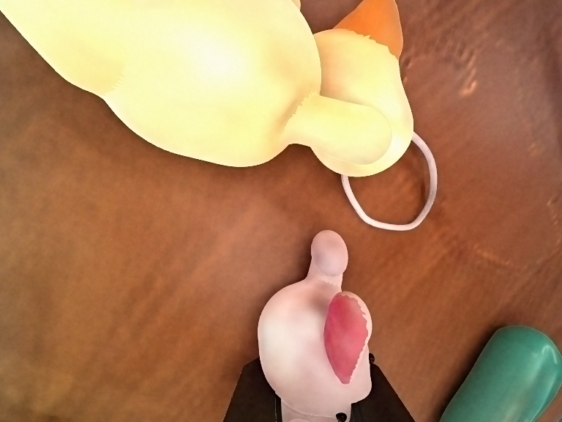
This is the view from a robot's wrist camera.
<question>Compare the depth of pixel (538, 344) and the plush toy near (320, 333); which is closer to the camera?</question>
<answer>the plush toy near (320, 333)</answer>
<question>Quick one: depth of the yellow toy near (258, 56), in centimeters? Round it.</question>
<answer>Its depth is about 4 centimeters.</answer>
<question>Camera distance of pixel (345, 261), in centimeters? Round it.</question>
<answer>I'd estimate 8 centimeters.</answer>
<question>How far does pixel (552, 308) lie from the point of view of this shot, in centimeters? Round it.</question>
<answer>The depth is 15 centimeters.</answer>
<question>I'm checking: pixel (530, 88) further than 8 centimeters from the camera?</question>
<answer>Yes.</answer>
